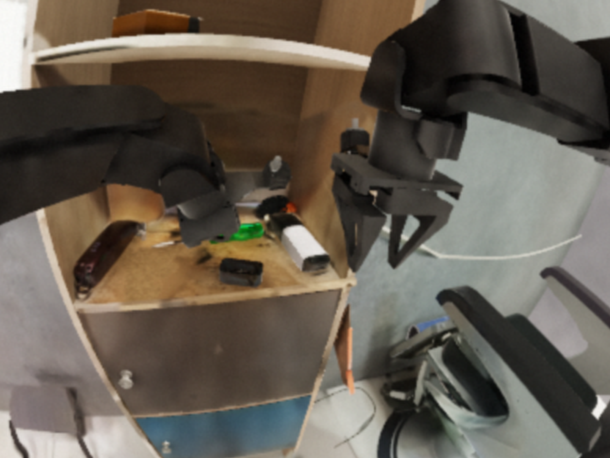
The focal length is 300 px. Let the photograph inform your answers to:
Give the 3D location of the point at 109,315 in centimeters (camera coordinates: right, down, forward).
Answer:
(-25.2, 10.5, 32.0)

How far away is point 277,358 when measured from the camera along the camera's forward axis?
1.508 feet

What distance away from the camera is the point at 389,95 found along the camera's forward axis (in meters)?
0.189

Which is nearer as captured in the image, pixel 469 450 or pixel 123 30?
pixel 123 30

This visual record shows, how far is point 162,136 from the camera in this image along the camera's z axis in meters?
0.214

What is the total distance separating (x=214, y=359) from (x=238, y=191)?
10.28 inches

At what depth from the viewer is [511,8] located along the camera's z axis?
0.130m

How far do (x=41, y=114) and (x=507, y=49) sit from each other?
26.8cm

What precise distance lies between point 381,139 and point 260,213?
1.223 feet

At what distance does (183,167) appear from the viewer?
23.3 cm

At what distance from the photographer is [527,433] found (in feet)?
1.245

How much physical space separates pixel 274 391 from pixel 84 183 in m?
0.485

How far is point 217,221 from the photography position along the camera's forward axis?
322 mm

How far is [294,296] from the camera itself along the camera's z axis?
0.400 metres

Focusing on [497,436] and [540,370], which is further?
[497,436]

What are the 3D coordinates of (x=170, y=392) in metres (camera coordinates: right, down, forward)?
(-0.235, 0.273, 0.429)

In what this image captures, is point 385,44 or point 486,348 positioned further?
point 486,348
